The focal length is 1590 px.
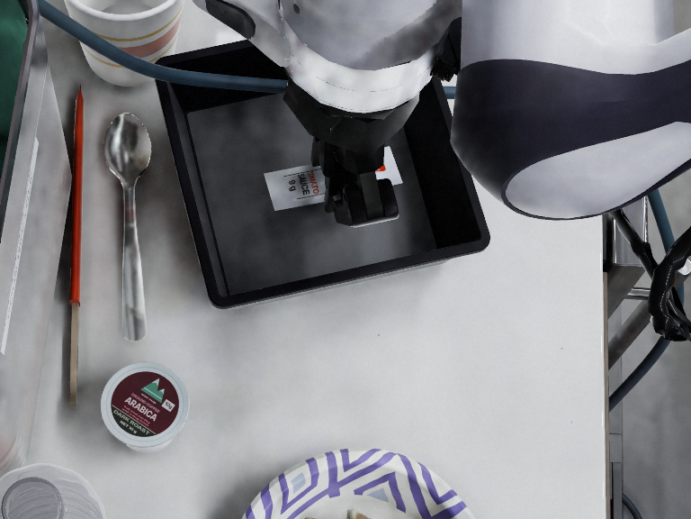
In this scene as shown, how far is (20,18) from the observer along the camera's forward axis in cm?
84.2

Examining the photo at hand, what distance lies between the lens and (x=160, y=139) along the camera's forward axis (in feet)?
3.34

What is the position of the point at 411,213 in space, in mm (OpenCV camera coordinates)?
(42, -29, 1013)

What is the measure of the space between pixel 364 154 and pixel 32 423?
258mm

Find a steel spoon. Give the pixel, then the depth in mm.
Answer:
(122,155), 1011 mm

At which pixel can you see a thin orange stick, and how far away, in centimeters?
(74,321), 96.2 centimeters

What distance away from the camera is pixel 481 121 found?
0.68 metres

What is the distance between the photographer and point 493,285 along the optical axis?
1003 millimetres

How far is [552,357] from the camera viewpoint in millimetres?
990

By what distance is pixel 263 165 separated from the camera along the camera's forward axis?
1.02 m

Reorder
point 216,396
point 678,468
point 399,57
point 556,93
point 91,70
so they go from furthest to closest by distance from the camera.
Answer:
point 678,468 > point 91,70 > point 216,396 > point 399,57 > point 556,93

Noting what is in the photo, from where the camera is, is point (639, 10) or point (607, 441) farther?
point (607, 441)

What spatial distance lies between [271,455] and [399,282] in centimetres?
13.7

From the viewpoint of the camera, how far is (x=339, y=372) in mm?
974

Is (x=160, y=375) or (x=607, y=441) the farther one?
(x=607, y=441)

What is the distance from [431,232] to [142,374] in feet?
0.69

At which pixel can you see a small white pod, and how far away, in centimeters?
[148,410], 91.0 centimeters

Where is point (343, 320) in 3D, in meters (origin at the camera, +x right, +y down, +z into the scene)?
(-0.001, 0.038, 0.986)

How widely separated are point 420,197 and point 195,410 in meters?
0.20

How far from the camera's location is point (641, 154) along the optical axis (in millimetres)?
667
